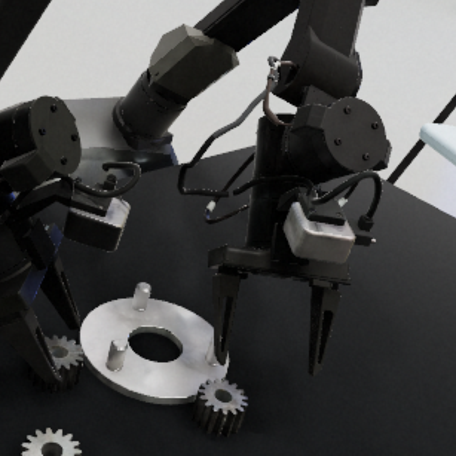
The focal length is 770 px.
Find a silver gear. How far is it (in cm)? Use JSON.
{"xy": [208, 410], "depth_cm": 61.6}
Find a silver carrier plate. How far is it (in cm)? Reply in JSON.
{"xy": [173, 379], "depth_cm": 65.6}
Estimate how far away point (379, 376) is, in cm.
74.4
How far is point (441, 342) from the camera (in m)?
0.825
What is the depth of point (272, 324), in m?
0.779
